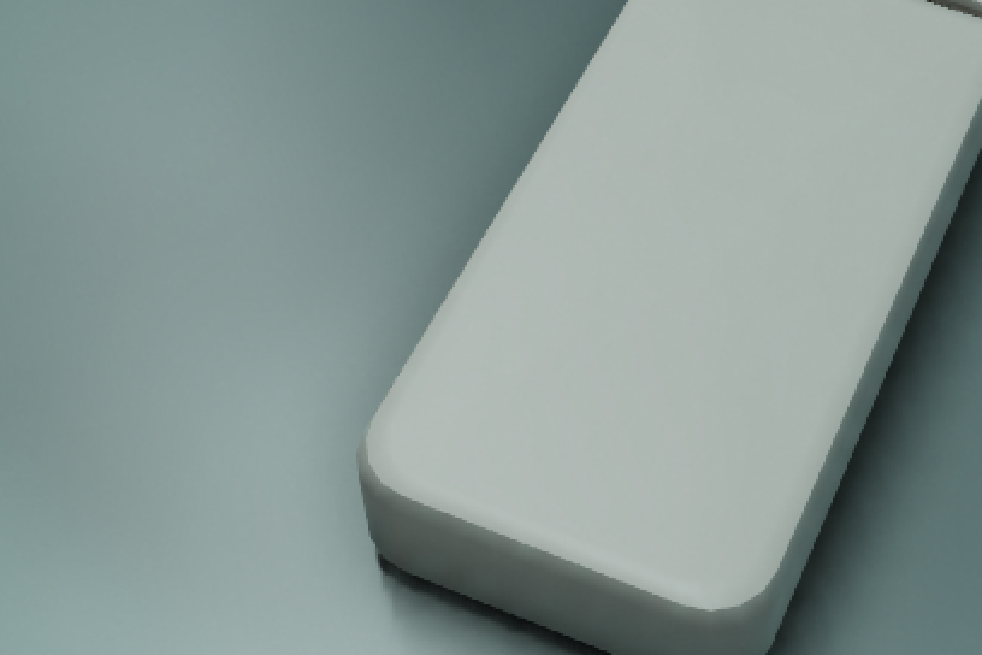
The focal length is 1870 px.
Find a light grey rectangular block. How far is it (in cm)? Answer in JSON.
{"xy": [704, 362], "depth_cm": 18.8}
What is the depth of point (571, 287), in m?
0.192
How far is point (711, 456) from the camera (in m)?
0.182
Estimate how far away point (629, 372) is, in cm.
18.7
